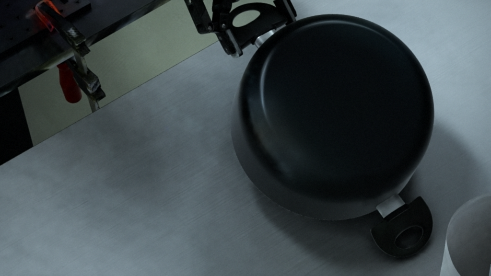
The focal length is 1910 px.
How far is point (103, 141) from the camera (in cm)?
245.6
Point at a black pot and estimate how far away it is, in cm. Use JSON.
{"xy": [356, 103], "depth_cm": 227.5}
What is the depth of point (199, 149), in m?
2.443
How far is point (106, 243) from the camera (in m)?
2.369
